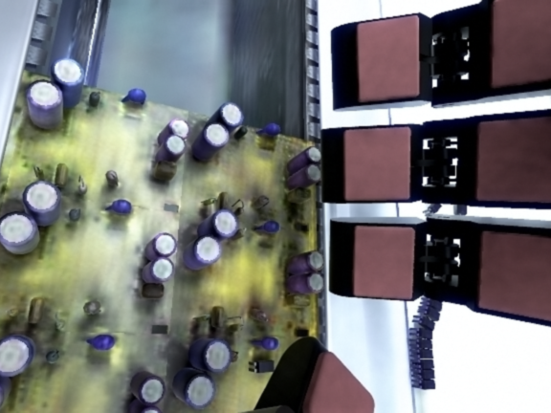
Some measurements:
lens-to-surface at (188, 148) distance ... 176 mm
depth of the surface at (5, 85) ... 142 mm
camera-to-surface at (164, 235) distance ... 141 mm
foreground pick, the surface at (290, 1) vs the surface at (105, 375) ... the surface at (105, 375)
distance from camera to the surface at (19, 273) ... 131 mm
